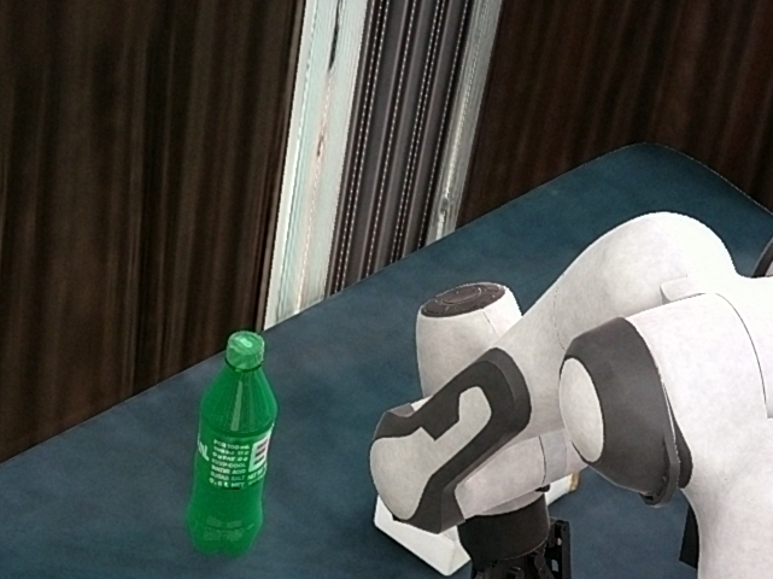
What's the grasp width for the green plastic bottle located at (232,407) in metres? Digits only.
0.06
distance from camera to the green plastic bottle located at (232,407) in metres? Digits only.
2.53
